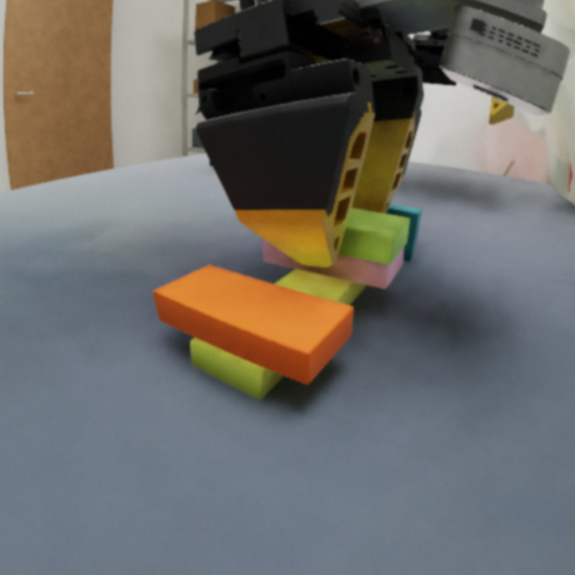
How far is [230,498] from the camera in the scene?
0.261 ft

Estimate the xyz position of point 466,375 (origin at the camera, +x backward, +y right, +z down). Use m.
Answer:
(-0.121, 0.065, 0.034)

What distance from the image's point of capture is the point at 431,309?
164 millimetres

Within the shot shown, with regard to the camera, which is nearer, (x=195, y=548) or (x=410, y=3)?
(x=195, y=548)

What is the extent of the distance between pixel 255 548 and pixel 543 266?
0.239m

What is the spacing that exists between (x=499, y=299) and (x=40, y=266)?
0.256 m

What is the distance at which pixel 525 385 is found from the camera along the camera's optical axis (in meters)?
0.113

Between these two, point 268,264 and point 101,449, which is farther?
point 268,264

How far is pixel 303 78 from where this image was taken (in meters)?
0.097

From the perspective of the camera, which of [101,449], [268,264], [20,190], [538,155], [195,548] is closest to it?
[195,548]

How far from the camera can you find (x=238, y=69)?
10.7 cm

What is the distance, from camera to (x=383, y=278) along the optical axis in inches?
5.88

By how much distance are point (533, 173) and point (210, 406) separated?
2.372ft

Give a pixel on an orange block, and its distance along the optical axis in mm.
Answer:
[215,315], 110 mm

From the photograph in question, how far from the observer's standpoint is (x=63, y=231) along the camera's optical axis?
23.4 centimetres

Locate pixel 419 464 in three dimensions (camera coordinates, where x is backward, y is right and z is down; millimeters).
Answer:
(-89, 36, 50)

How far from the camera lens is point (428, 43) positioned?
1.046 feet

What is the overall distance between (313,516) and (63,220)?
0.929 ft

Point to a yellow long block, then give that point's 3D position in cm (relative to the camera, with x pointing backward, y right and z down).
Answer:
[238,378], at (-11.2, -1.5, 2.9)
